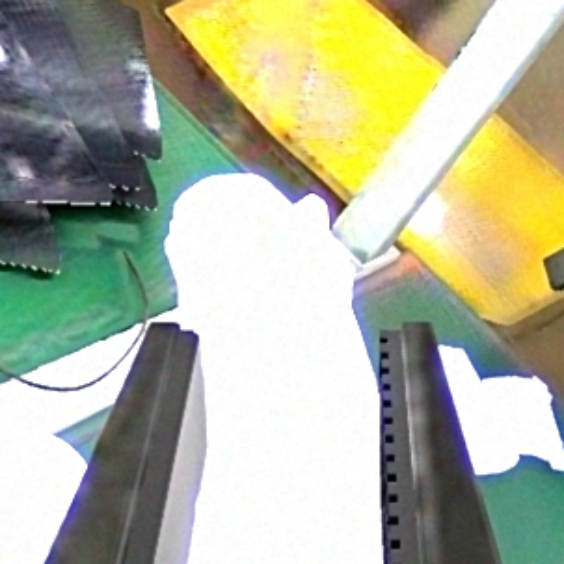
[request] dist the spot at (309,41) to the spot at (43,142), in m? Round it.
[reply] Approx. 0.75 m
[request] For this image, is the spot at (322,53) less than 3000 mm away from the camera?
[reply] Yep
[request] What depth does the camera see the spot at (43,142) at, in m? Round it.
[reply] Approx. 0.74 m
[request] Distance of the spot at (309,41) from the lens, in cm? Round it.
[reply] Approx. 144 cm
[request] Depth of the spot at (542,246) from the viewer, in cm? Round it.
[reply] Approx. 131 cm
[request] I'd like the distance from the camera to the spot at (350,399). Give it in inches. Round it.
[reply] Approx. 7 in
